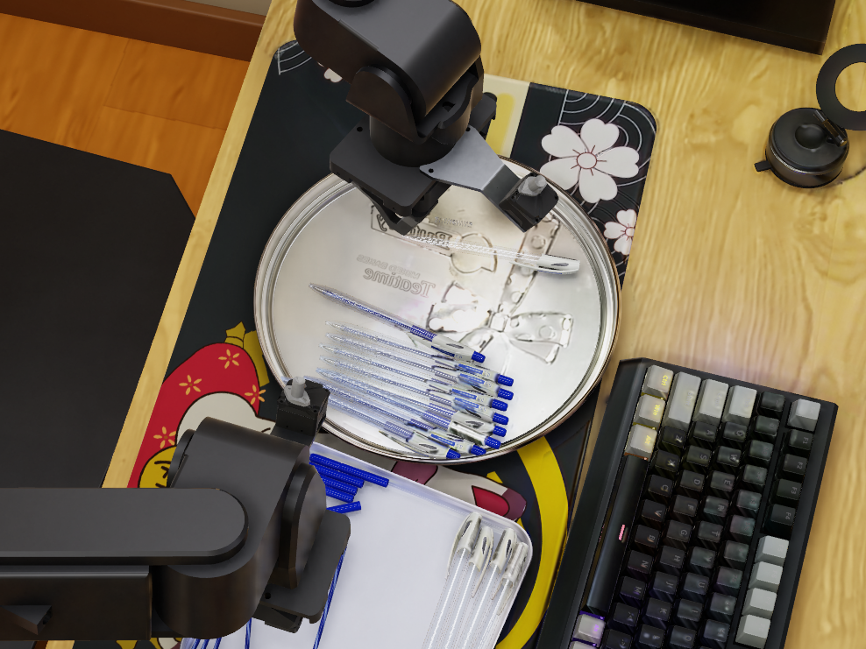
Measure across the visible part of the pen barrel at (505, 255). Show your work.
True size: about 12.7 cm
Opposite edges: (402, 238), (578, 268)
Apparent size = sqrt((578 - 402)^2 + (268 - 238)^2) = 179 px
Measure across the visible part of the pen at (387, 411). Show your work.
True size: about 12.8 cm
Opposite edges: (304, 374), (471, 449)
Apparent size = sqrt((471 - 304)^2 + (449 - 374)^2) = 183 px
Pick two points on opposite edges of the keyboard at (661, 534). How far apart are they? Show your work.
True size: about 14.9 cm
Opposite edges: (575, 514), (801, 568)
Apparent size = sqrt((801 - 575)^2 + (568 - 514)^2) = 232 px
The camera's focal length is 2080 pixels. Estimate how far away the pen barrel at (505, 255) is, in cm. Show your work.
Distance from the camera = focal length * true size / apparent size = 2080 * 12.7 / 179 = 147.6 cm
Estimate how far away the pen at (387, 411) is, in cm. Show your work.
Distance from the camera = focal length * true size / apparent size = 2080 * 12.8 / 183 = 145.5 cm
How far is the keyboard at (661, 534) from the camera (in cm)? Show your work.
Distance from the camera = focal length * true size / apparent size = 2080 * 14.9 / 232 = 133.6 cm
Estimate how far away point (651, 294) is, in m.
1.471
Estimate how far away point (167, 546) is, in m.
1.047
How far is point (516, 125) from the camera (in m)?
1.548
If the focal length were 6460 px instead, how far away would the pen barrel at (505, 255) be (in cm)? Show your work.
Distance from the camera = focal length * true size / apparent size = 6460 * 12.7 / 179 = 458.3 cm
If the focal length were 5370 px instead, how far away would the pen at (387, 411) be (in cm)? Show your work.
Distance from the camera = focal length * true size / apparent size = 5370 * 12.8 / 183 = 375.6 cm
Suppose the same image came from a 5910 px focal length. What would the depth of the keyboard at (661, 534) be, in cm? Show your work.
Distance from the camera = focal length * true size / apparent size = 5910 * 14.9 / 232 = 379.6 cm
